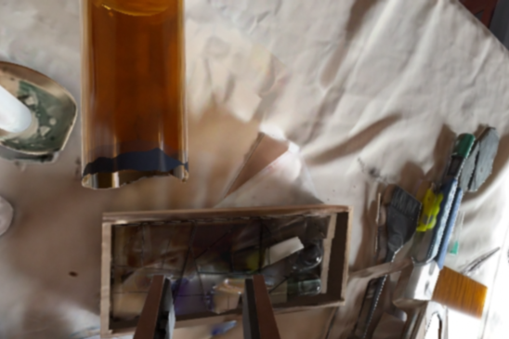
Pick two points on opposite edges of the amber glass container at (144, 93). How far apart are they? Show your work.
True span ≈ 7.0 cm
Edges: (80, 94), (186, 93)
Span in pixels = √((186 − 80)² + (94 − 93)²) = 106 px
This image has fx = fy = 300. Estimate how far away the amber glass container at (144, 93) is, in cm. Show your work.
Depth = focal length × true span / span in pixels = 300 × 7.0 / 106 = 19.8 cm
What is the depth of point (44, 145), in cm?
22.7
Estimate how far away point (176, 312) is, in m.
0.235
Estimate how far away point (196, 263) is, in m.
0.241
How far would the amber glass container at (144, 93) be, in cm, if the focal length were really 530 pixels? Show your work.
Depth = focal length × true span / span in pixels = 530 × 7.0 / 106 = 35.0 cm
